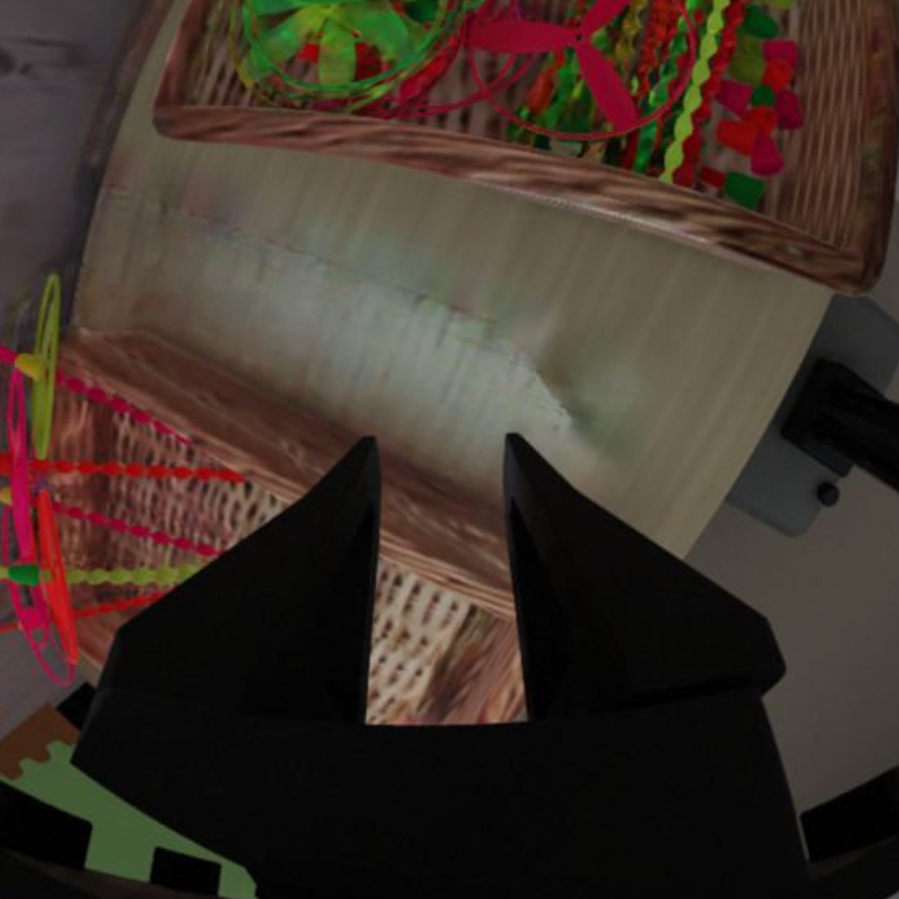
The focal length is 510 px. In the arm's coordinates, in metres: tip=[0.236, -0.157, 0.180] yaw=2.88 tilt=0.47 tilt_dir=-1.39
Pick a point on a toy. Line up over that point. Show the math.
Toy: at (41, 365)
Where the gripper would land: (513, 356)
Gap right in the picture: about -0.297 m
Gap up in the picture: about 0.015 m
Picture right, in the arm's axes = (cos(yaw), sin(yaw)) = (cos(2.88), sin(2.88)) = (-0.966, 0.259)
Picture up, in the arm's axes = (-sin(yaw), cos(yaw)) = (-0.259, -0.966)
Move = gap right * picture right + gap up * picture up = -0.297 * (-0.966, 0.259) + 0.015 * (-0.259, -0.966) = (0.283, -0.091) m
Goal = tip + move = (0.236, -0.157) + (0.283, -0.091) = (0.519, -0.248) m
Distance to move = sqrt(0.283^2 + (-0.091)^2) = 0.297 m
Lined up to begin with (within 0.02 m)? 0.297 >= 0.02, so no
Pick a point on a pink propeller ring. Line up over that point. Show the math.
Pink propeller ring: at (618, 113)
Where the gripper would land: (513, 356)
Gap right in the picture: about 0.062 m
Gap up in the picture: about 0.136 m
Picture right, in the arm's axes = (cos(yaw), sin(yaw)) = (cos(2.88), sin(2.88)) = (-0.966, 0.259)
Picture up, in the arm's axes = (-sin(yaw), cos(yaw)) = (-0.259, -0.966)
Move = gap right * picture right + gap up * picture up = 0.062 * (-0.966, 0.259) + 0.136 * (-0.259, -0.966) = (-0.095, -0.115) m
Goal = tip + move = (0.236, -0.157) + (-0.095, -0.115) = (0.141, -0.272) m
Distance to move = sqrt((-0.095)^2 + (-0.115)^2) = 0.149 m
Lined up to begin with (within 0.02 m)? 0.149 >= 0.02, so no
